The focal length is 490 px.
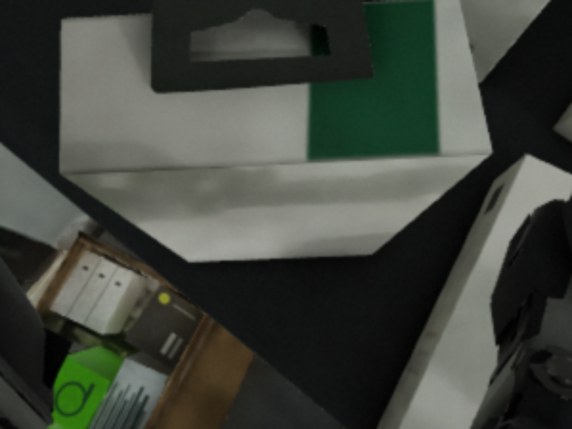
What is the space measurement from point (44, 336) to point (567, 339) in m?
0.118

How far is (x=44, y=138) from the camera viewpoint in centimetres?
27.6

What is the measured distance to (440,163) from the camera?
118 mm

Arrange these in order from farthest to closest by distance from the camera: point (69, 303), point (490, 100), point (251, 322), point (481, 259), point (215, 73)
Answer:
point (69, 303) > point (490, 100) > point (251, 322) > point (481, 259) > point (215, 73)

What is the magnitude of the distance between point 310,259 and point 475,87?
16.1cm

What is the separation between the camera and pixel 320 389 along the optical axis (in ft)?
0.823

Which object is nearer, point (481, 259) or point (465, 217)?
point (481, 259)

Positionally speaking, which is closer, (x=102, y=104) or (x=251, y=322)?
(x=102, y=104)

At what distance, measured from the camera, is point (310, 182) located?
12.8 cm

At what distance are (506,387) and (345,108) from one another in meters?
0.066

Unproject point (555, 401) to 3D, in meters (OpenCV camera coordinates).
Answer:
(0.039, 0.027, 0.075)

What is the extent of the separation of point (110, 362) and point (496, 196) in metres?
1.006

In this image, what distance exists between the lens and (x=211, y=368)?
1040mm

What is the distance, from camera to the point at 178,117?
0.373ft

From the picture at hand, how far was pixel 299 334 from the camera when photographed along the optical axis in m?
0.256

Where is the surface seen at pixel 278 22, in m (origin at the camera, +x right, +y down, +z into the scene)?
(-0.002, -0.048, 0.120)

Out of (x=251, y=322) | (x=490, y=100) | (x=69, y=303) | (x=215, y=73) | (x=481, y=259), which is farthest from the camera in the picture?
(x=69, y=303)

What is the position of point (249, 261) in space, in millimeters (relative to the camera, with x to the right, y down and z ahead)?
(-20, 25, 264)

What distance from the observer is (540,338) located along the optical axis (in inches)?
3.64

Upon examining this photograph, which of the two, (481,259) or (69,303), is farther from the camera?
(69,303)

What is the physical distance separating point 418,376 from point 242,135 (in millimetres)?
153

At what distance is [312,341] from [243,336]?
0.036 meters

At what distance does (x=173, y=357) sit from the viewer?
1.030m
